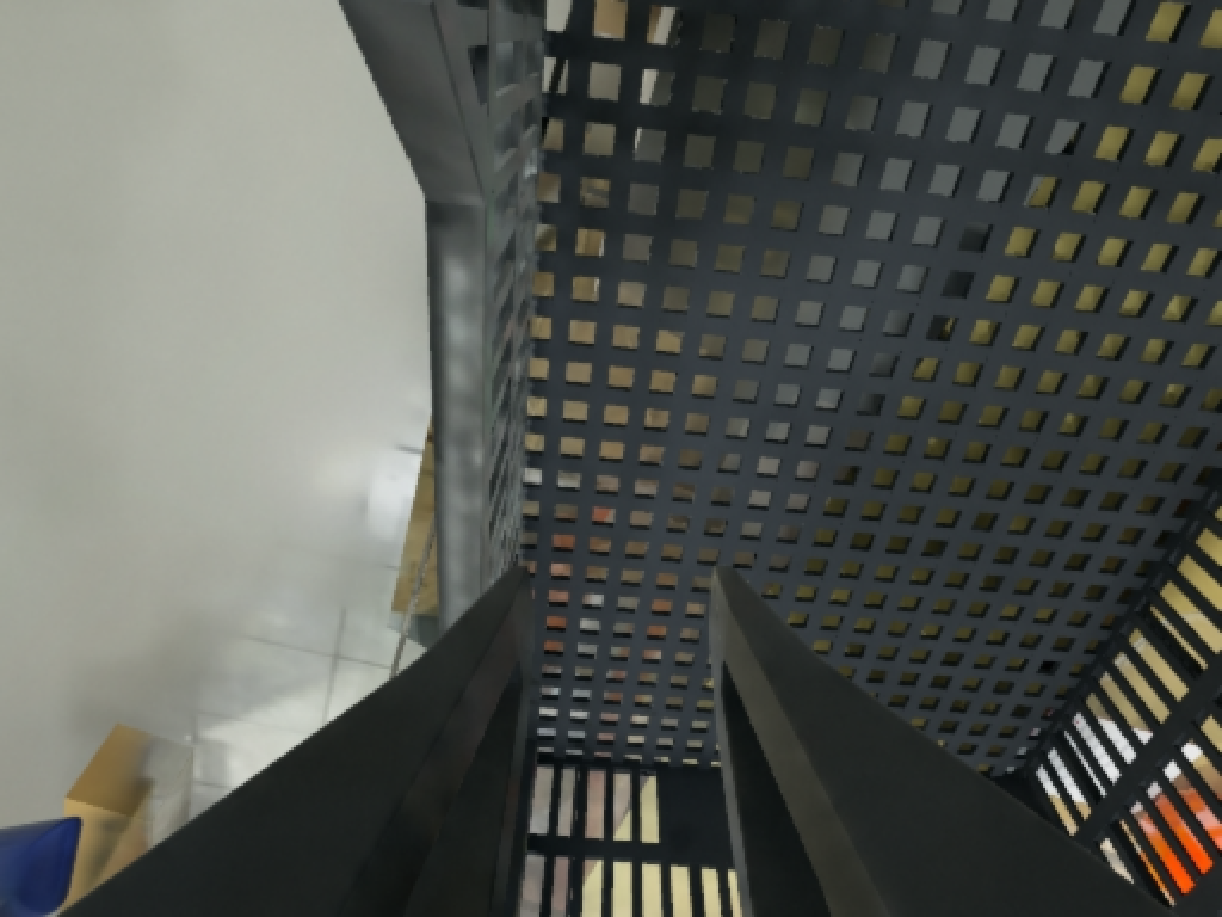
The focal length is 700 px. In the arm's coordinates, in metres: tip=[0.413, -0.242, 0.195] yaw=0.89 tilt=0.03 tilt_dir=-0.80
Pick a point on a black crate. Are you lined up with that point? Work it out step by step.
Black crate: at (480, 173)
Where the gripper would land: (624, 287)
Offset right in the image ≈ -0.023 m
Offset up in the image ≈ 0.057 m
Image right, in the arm's axes = (cos(yaw), sin(yaw)) = (cos(0.89), sin(0.89)) = (0.629, 0.777)
Image up, in the arm's axes = (-sin(yaw), cos(yaw)) = (-0.777, 0.629)
Move = offset right × image right + offset up × image up = -0.023 × (0.629, 0.777) + 0.057 × (-0.777, 0.629) = (-0.059, 0.018) m
New position = tip + move = (0.413, -0.242) + (-0.059, 0.018) = (0.354, -0.224) m
Length of the move = √((-0.059)² + 0.018²) = 0.062 m
Lined up (within 0.02 m)? 0.062 ≥ 0.02, so no
